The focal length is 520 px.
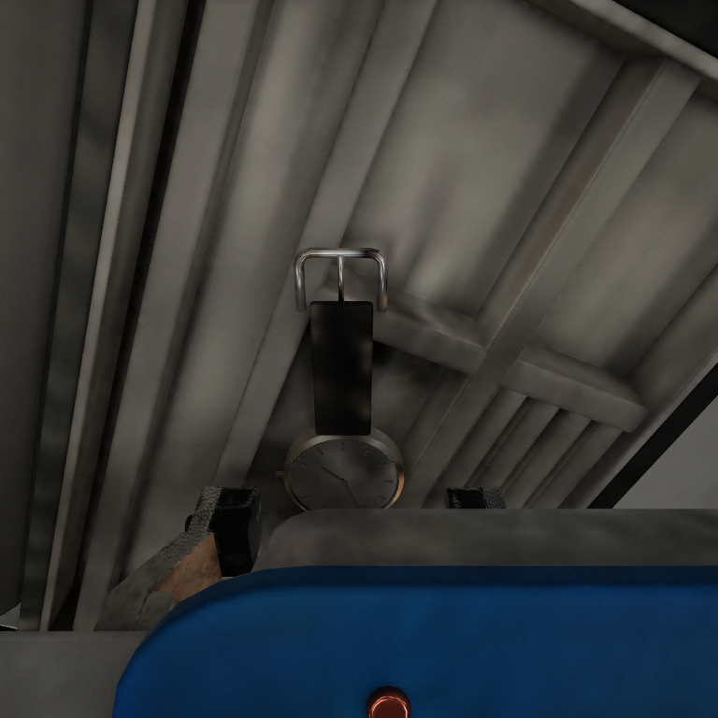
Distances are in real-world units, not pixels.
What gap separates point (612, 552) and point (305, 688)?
0.134ft

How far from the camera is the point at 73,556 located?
18.6 centimetres

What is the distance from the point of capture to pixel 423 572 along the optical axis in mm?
58

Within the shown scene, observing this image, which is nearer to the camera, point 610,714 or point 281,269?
point 610,714

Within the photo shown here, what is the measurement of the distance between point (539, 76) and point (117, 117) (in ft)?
0.291

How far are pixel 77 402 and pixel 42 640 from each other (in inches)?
2.33

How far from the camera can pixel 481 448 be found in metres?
0.146

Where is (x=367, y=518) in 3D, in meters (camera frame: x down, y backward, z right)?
(0.024, -0.078, 0.001)

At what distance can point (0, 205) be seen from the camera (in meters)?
0.105

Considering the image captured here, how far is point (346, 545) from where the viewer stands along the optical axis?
68 millimetres

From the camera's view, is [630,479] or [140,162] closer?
[140,162]

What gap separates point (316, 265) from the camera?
0.118 meters

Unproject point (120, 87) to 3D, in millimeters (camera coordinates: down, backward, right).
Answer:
(-51, -97, -45)

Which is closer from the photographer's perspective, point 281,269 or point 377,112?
point 377,112

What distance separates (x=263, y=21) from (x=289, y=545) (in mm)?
98

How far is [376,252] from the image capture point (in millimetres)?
114

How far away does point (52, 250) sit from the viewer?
0.120 meters
